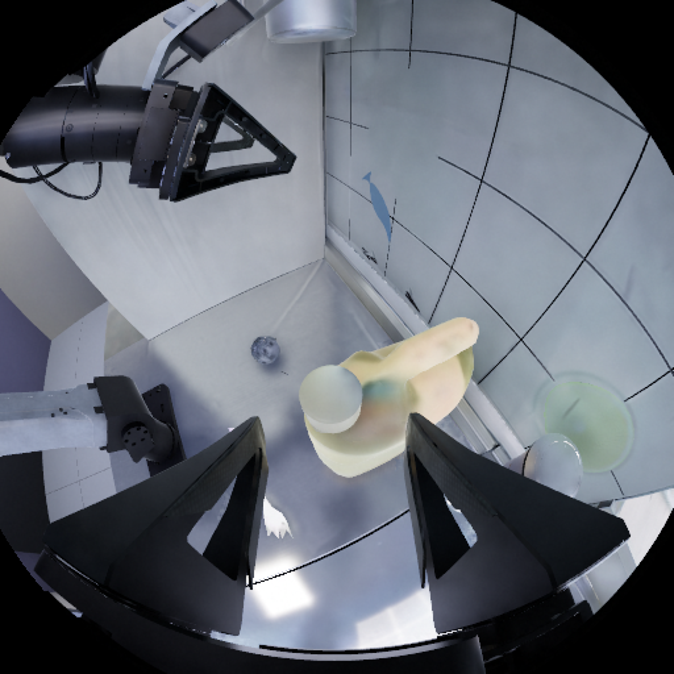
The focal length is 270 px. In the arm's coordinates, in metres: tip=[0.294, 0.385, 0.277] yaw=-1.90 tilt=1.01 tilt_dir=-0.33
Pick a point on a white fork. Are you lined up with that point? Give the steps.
White fork: pixel (273, 521)
Where the gripper would land if it went straight down: (341, 476)
Error right in the image ≈ -0.088 m
Error up in the image ≈ -0.062 m
Image right, in the arm's axes = (cos(yaw), sin(yaw)) = (cos(-1.90), sin(-1.90)) = (-0.323, -0.946)
Image up, in the arm's axes = (-sin(yaw), cos(yaw)) = (0.946, -0.323)
Move = error right × image right + error up × image up = -0.088 × (-0.323, -0.946) + (-0.062) × (0.946, -0.323) = (-0.030, 0.103) m
New position = tip + move = (0.294, 0.385) + (-0.030, 0.103) = (0.264, 0.488) m
Distance to move = √((-0.030)² + 0.103²) = 0.107 m
Lined up (within 0.02 m)? 0.107 ≥ 0.02, so no
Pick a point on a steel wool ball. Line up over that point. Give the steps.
Steel wool ball: pixel (262, 344)
Where the gripper would land if it went straight down: (341, 476)
Error right in the image ≈ -0.110 m
Error up in the image ≈ 0.187 m
Image right, in the arm's axes = (cos(yaw), sin(yaw)) = (cos(-1.90), sin(-1.90)) = (-0.323, -0.946)
Image up, in the arm's axes = (-sin(yaw), cos(yaw)) = (0.946, -0.323)
Move = error right × image right + error up × image up = -0.110 × (-0.323, -0.946) + 0.187 × (0.946, -0.323) = (0.212, 0.044) m
New position = tip + move = (0.294, 0.385) + (0.212, 0.044) = (0.506, 0.429) m
Distance to move = √(0.212² + 0.044²) = 0.217 m
Lined up already (within 0.02 m)? 0.217 ≥ 0.02, so no
